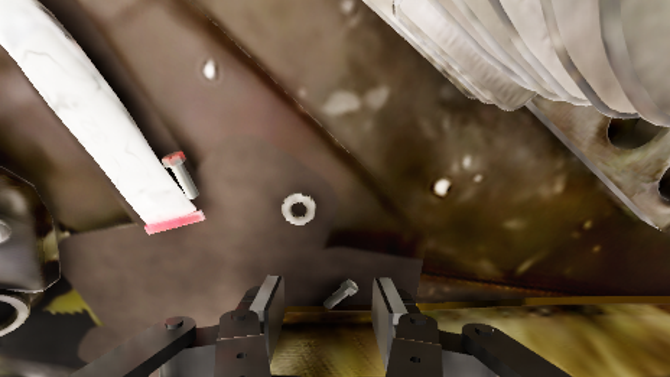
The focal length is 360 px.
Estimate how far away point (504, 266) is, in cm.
17.7
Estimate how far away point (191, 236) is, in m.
0.170
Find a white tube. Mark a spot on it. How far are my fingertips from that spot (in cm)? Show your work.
Where the fingertips would meet: at (328, 303), depth ≈ 15.3 cm
White tube: at (78, 77), depth ≈ 12.5 cm
Ahead = object depth - fingertip depth = 12.5 - 15.3 = -2.8 cm
Right of the fingertips ≈ -8.8 cm
Down from the fingertips ≈ -8.4 cm
Distance = √(ahead² + right² + down²) = √((-2.8)² + (-8.8)² + (-8.4)²) = 12.5 cm
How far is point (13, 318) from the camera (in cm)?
17.2
